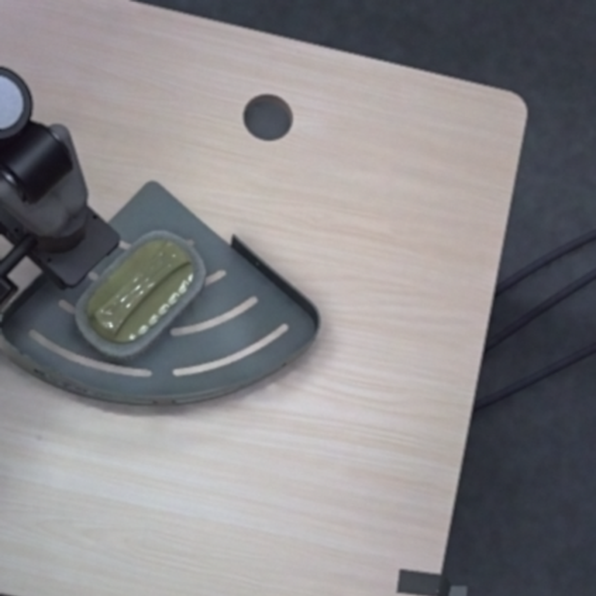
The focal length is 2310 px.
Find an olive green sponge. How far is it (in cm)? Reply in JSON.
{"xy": [134, 324], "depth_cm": 215.3}
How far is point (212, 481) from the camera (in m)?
2.163
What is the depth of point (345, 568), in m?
2.164
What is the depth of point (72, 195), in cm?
198.3
